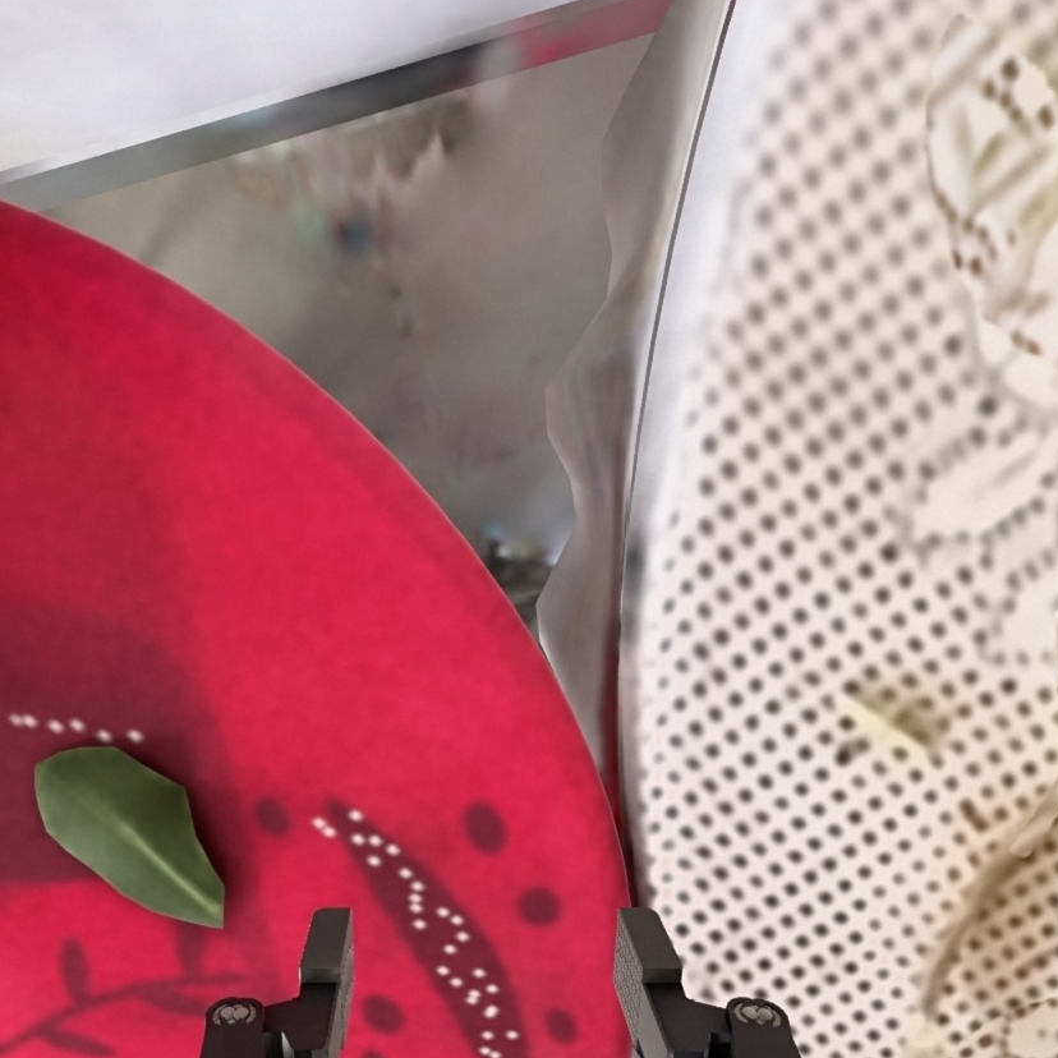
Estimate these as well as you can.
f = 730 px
Query: Longest visible extent of the leaf at pixel (146, 818), in inches? Tell me briefly.
Result: Judging from the image, the leaf at pixel (146, 818) is about 2.4 inches long.
Query: How far from the camera would you say the leaf at pixel (146, 818) is, in inches? Tell me briefly.
Result: The estimated depth of the leaf at pixel (146, 818) from the camera is 8.0 inches.
